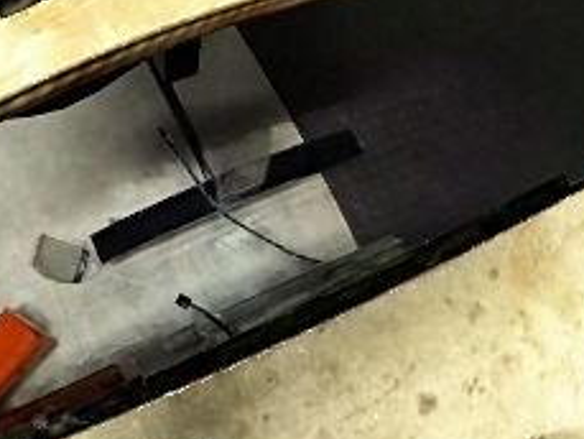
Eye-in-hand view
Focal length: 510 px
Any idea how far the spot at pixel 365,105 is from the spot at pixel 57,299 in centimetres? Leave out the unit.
89.3
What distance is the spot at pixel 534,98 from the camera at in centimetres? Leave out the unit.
147.4
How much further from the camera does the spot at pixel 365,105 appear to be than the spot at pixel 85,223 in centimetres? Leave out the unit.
23.4
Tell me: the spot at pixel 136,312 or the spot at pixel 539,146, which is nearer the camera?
spot at pixel 136,312
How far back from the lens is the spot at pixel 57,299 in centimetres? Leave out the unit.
101.6
